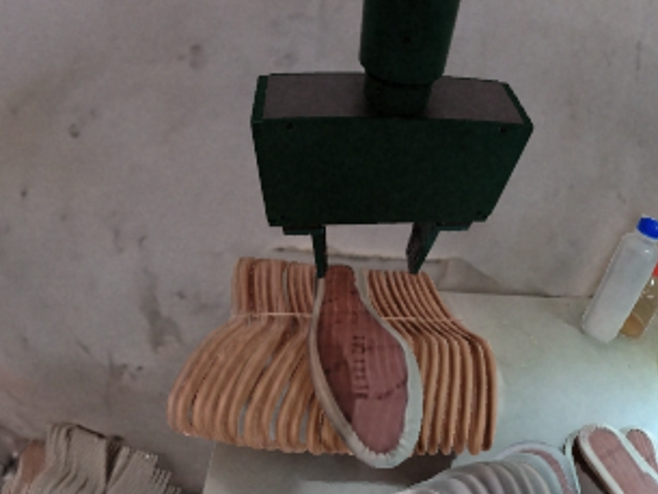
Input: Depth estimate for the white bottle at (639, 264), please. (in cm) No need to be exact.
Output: about 37 centimetres
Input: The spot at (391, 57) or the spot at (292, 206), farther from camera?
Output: the spot at (292, 206)
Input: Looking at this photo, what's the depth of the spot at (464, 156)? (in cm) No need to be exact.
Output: about 21 centimetres
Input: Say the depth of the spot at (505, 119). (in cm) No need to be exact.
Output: about 19 centimetres
